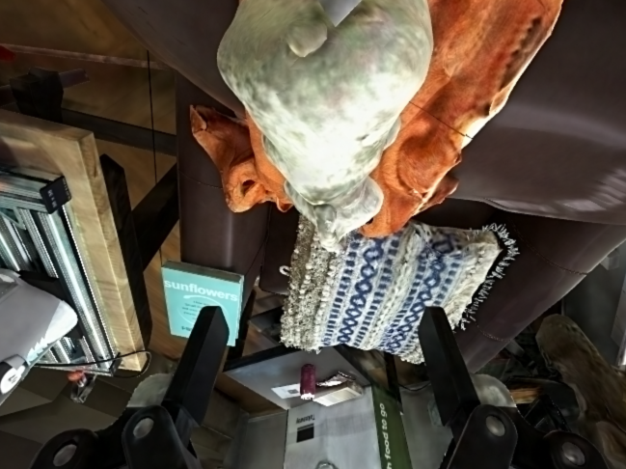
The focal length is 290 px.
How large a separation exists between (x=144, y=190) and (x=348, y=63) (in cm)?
140.6

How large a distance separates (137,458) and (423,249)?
596 mm

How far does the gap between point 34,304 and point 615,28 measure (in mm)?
745

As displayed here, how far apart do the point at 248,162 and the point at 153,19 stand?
15.7 cm

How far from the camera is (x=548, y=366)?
45.76 inches

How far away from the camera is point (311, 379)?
1236 mm

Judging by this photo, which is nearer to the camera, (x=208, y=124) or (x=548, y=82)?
(x=548, y=82)

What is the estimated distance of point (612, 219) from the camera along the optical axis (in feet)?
1.081

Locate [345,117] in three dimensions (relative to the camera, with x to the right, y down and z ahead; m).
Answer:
(0.016, -0.056, 0.131)

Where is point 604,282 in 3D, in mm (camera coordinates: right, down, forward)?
(1225, 196, 1140)

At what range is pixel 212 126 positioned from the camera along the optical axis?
1.279 ft

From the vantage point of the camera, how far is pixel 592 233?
511 mm

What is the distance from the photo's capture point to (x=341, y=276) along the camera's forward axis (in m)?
0.641

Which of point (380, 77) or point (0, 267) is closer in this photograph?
point (380, 77)

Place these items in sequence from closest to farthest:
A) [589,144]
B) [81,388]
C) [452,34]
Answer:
[452,34], [589,144], [81,388]

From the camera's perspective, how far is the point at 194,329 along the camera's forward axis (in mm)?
114

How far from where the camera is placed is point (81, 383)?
0.670m
